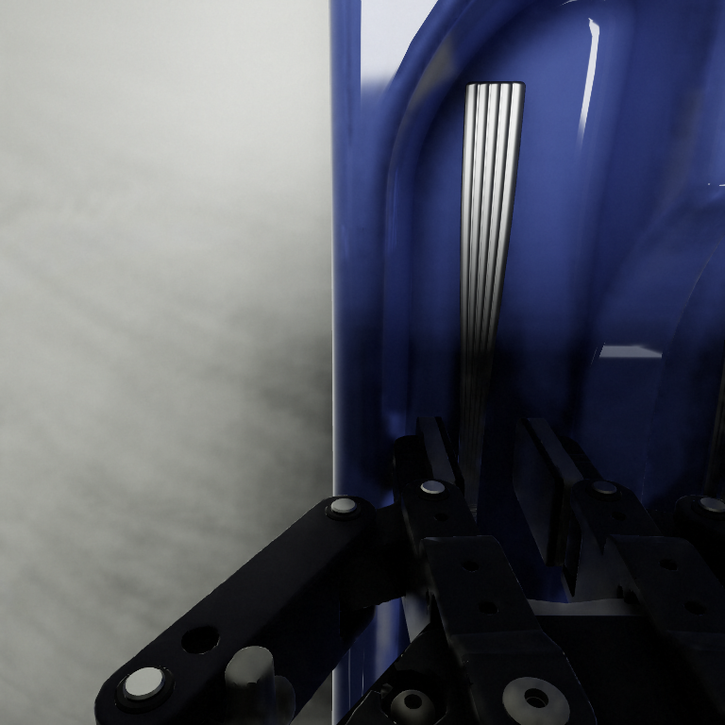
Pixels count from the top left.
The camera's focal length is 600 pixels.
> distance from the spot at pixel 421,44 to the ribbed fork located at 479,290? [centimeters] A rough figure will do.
7 centimeters
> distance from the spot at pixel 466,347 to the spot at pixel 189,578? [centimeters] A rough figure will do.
13 centimeters
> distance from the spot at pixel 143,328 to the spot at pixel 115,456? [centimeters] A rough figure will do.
5 centimeters
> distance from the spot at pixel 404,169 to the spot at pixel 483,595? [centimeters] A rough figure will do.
9 centimeters
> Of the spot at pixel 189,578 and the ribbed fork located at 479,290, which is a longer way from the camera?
the spot at pixel 189,578
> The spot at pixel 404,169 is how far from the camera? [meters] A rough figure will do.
0.13 meters
